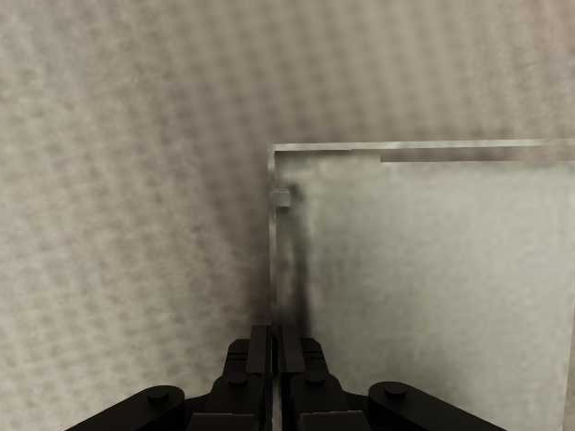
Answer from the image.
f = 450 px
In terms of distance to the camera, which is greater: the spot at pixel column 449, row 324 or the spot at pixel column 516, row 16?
The spot at pixel column 516, row 16, it's more distant.
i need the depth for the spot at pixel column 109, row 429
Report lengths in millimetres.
90mm, roughly.
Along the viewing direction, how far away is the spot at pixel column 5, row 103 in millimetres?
Maybe 186mm.
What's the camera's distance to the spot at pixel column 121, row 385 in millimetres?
Maybe 207mm.
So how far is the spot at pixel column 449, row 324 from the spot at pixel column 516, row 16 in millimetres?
I'd say 128mm.
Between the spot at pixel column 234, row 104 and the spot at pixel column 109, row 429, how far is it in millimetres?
Best guess: 136mm.
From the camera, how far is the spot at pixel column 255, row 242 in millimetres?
Estimated at 200mm.
